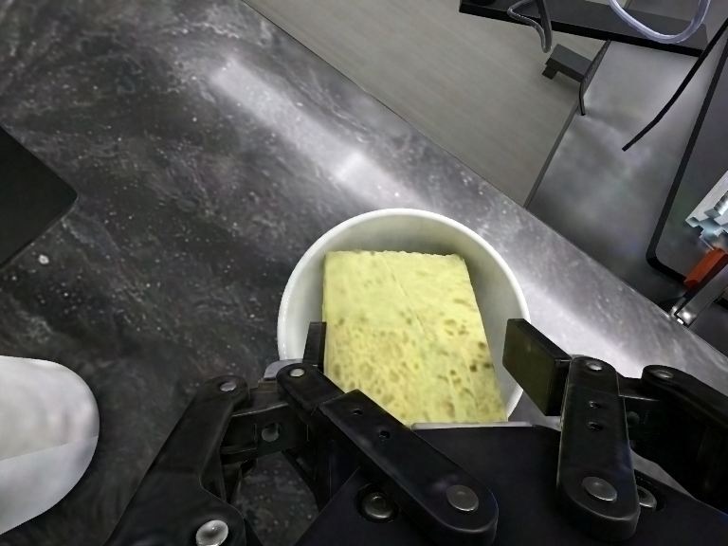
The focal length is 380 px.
The pale curved cable at (x=683, y=36) appears at a camera distance of 0.253 m.
Of the spot at (x=696, y=56) and the spot at (x=224, y=142), the one with the larger depth is the spot at (x=696, y=56).
In this image, the depth of the spot at (x=637, y=295) is roughly 0.243 m.
Measured from the camera, the spot at (x=105, y=55) is 0.260 m away.
Of the spot at (x=206, y=179) and the spot at (x=515, y=518), the more distant from the viewpoint is the spot at (x=206, y=179).
The direct distance between the spot at (x=224, y=142) and the pale curved cable at (x=683, y=36) works out to 0.312 m.
